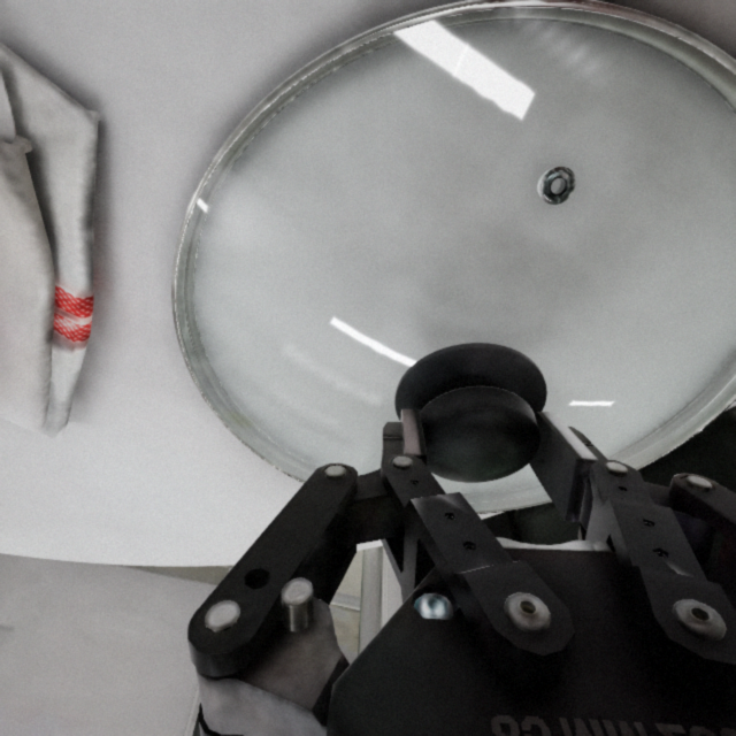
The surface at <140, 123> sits 6 in from the camera.
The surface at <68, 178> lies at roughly 6 in from the camera.
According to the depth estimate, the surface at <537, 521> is 18 in from the camera.
